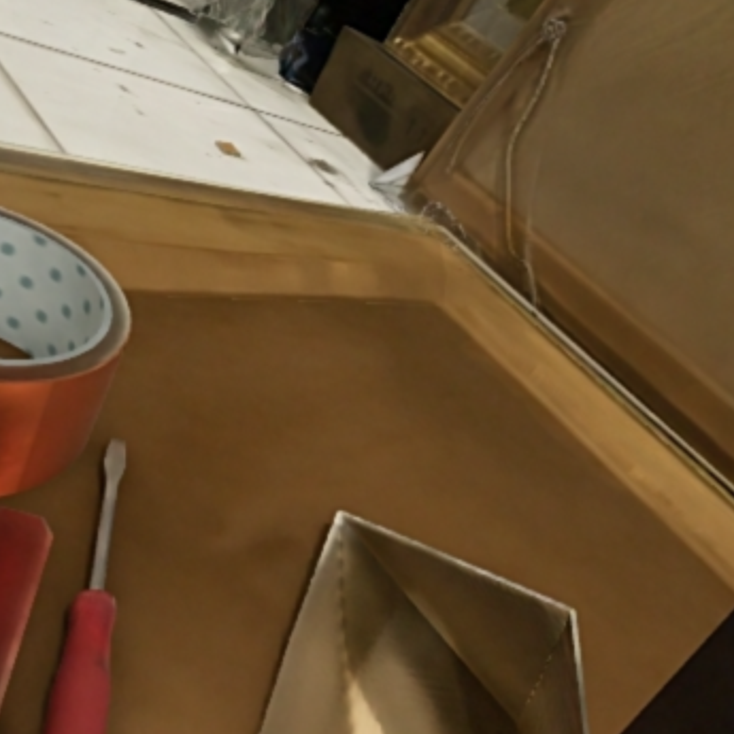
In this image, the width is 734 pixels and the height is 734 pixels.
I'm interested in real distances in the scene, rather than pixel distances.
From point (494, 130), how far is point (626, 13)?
0.497 feet

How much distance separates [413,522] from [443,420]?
0.105 metres

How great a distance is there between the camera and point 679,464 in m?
0.538

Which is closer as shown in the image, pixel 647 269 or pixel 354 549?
pixel 354 549

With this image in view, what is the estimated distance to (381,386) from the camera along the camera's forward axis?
41.3 cm

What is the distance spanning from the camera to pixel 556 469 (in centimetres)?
44.3

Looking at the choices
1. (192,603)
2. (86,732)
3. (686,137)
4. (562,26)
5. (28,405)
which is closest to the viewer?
(86,732)

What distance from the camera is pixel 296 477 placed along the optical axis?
1.007 feet

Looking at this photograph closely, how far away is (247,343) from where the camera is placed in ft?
1.228

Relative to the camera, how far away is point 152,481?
0.856 ft

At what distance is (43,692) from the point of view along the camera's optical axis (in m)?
0.180

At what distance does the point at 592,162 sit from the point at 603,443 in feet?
1.035

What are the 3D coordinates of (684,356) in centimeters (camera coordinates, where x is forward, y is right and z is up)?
(62.5, 27.2, 0.6)

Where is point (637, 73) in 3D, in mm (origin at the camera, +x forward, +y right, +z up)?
(686, 247, 266)

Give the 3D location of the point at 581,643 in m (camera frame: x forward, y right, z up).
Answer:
(0.317, 0.097, -0.127)

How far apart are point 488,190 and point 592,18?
181 mm

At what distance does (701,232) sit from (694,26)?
18.6 centimetres

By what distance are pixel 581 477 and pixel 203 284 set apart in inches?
10.36

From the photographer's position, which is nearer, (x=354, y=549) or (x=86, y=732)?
(x=86, y=732)

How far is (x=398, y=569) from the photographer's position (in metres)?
0.262

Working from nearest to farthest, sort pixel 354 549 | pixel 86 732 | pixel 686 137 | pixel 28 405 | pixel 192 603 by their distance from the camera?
pixel 86 732 < pixel 28 405 < pixel 192 603 < pixel 354 549 < pixel 686 137

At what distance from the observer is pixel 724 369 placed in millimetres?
605

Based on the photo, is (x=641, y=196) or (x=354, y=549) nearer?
(x=354, y=549)
